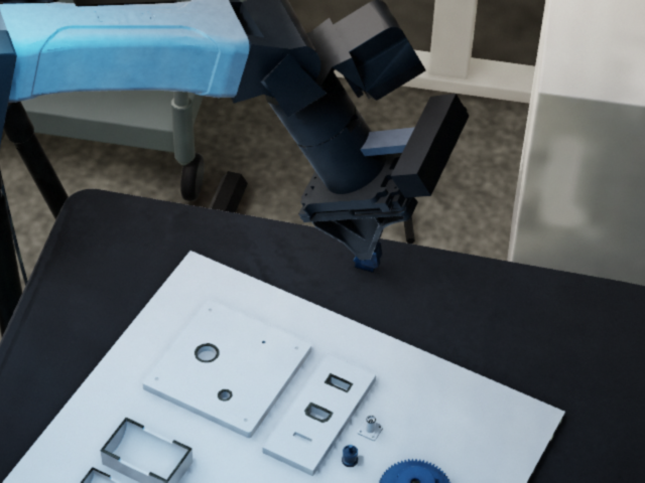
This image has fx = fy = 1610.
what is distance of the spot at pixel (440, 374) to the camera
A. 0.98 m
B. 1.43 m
B
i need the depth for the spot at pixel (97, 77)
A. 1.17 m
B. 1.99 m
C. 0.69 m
A
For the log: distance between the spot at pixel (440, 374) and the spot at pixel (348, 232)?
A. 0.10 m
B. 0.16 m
B
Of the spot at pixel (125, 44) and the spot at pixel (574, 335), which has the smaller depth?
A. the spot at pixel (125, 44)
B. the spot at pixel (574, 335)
A
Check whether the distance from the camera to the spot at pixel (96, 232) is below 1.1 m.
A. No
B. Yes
A
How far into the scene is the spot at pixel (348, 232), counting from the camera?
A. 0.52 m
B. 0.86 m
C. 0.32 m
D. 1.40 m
D
